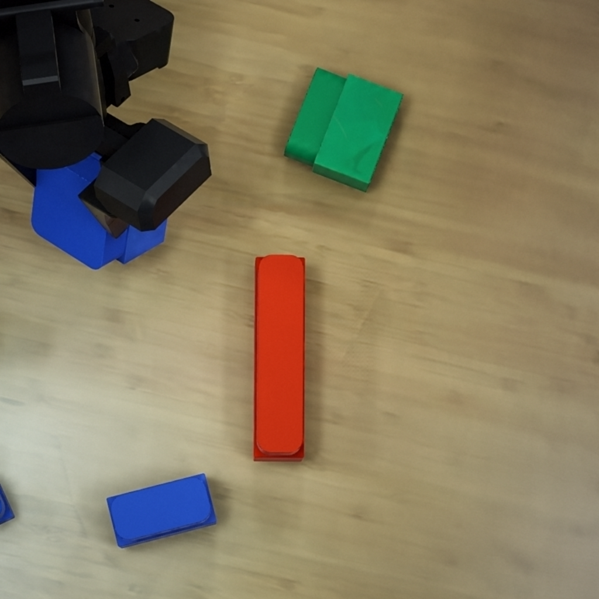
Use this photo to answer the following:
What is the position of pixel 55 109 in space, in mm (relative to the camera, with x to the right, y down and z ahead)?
(-127, -100, 1227)

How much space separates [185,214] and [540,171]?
0.766 feet

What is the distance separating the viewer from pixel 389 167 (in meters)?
1.53

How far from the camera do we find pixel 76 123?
1.24 metres

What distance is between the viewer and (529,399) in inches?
59.56

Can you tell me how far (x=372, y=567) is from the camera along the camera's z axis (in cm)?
149.5

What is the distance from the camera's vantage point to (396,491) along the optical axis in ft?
4.93

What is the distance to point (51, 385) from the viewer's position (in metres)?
1.50

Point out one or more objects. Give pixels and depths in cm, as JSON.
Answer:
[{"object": "red block", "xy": [272, 434], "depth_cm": 144.5}, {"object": "small blue block", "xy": [154, 509], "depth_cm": 143.7}, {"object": "green block", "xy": [338, 143], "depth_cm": 149.9}]

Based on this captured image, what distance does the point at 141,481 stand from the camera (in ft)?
4.91

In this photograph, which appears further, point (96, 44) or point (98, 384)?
point (98, 384)

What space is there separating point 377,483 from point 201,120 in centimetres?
26.2

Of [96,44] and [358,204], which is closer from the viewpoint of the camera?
[96,44]

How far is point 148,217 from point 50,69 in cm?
14.3

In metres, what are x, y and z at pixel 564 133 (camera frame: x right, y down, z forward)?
(0.173, -0.109, 1.537)

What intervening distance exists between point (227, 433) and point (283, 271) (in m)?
0.12

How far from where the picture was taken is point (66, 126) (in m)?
1.24
